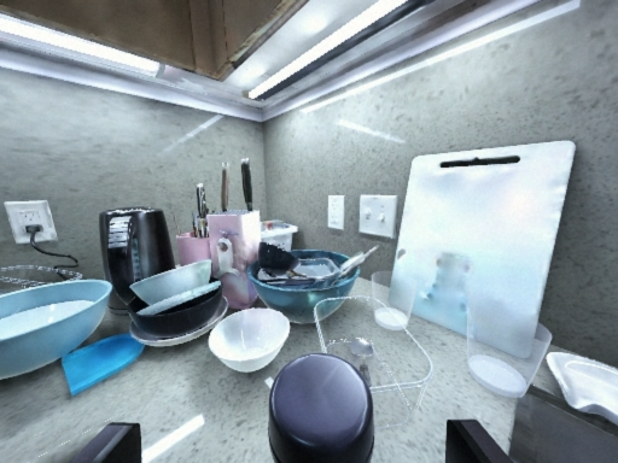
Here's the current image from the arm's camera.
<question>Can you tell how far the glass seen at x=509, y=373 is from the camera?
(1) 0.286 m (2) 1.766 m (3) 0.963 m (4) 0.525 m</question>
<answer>1</answer>
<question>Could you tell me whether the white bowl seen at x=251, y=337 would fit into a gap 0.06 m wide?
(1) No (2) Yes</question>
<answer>1</answer>
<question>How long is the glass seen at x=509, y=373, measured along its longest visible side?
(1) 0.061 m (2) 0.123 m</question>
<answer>2</answer>
